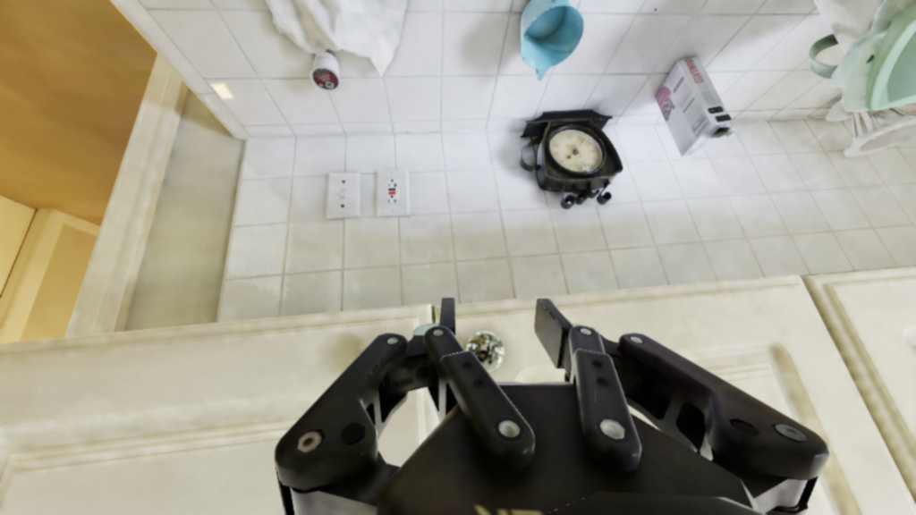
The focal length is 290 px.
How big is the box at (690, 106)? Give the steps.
Physical span ≈ 17.6 cm
Edges: (671, 70), (709, 143)
Span in the image = sqrt((709 - 671)^2 + (143 - 70)^2) = 82 px
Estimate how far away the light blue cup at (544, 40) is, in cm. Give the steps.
Physical span ≈ 9.6 cm
Edges: (520, 40), (580, 40)
Span in the image = 580 - 520 = 60 px
Distance from the camera = focal length * physical span / span in the image = 290 * 9.6 / 60 = 46.4 cm
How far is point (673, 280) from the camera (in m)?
0.614
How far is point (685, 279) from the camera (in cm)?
61.7
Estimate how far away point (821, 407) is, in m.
0.252
